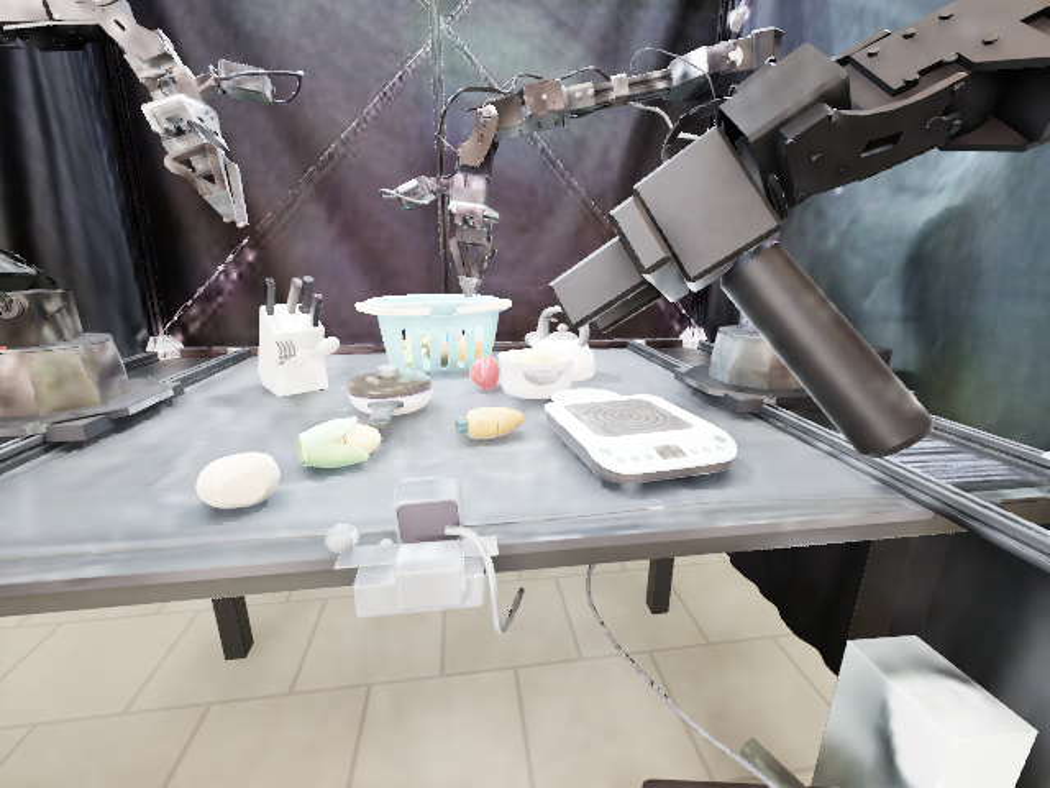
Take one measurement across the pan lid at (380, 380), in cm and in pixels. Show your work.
Real size ≈ 11.2 cm
Edge pixels: (347, 380), (432, 380)
Apparent size = 432 − 347 = 85 px
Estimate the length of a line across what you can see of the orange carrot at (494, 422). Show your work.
Real size ≈ 8.2 cm
Edge pixels: (454, 422), (523, 422)
Apparent size = 523 − 454 = 69 px
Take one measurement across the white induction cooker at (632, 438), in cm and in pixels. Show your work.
Real size ≈ 15.9 cm
Edge pixels: (568, 444), (723, 431)
Apparent size = √((723 − 568)² + (444 − 431)²) = 156 px
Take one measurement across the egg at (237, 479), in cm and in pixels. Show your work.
Real size ≈ 4.2 cm
Edge pixels: (235, 454), (241, 507)
Apparent size = √((241 − 235)² + (507 − 454)²) = 53 px
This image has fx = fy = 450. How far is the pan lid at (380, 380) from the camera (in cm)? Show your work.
Depth = focal length × real size ÷ apparent size = 450 × 11.2 ÷ 85 = 59.3 cm
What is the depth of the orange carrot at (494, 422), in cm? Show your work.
Depth = focal length × real size ÷ apparent size = 450 × 8.2 ÷ 69 = 53.5 cm
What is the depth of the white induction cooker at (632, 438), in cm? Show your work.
Depth = focal length × real size ÷ apparent size = 450 × 15.9 ÷ 156 = 45.9 cm
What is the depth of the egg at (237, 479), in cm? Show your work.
Depth = focal length × real size ÷ apparent size = 450 × 4.2 ÷ 53 = 35.7 cm
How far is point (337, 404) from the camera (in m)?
0.655
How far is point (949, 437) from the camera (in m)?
0.529
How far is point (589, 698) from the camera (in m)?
1.040
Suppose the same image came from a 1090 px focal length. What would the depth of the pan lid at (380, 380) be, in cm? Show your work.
Depth = focal length × real size ÷ apparent size = 1090 × 11.2 ÷ 85 = 143.6 cm
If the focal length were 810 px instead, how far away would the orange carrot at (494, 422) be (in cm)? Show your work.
Depth = focal length × real size ÷ apparent size = 810 × 8.2 ÷ 69 = 96.3 cm
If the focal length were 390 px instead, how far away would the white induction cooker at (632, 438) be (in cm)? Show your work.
Depth = focal length × real size ÷ apparent size = 390 × 15.9 ÷ 156 = 39.8 cm
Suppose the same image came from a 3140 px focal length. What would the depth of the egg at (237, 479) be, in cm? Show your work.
Depth = focal length × real size ÷ apparent size = 3140 × 4.2 ÷ 53 = 248.8 cm
